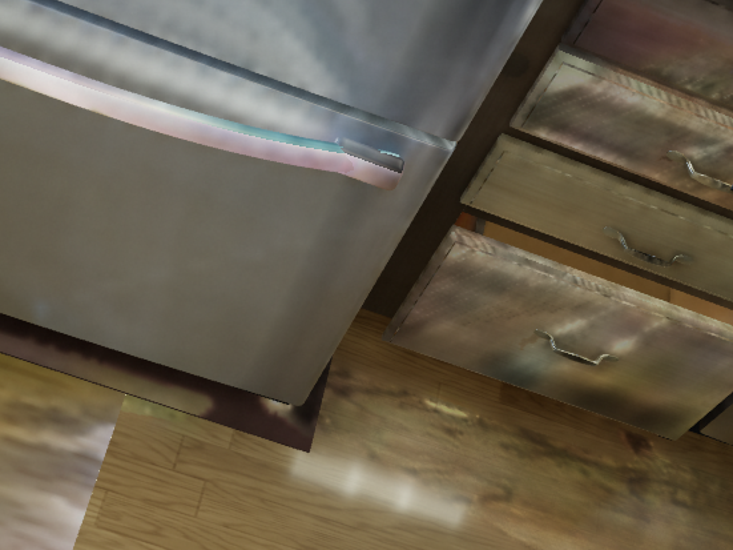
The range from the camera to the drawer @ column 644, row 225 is 5.3 feet.
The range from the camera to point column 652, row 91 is 4.8 feet.
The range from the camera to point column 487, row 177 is 5.3 feet.
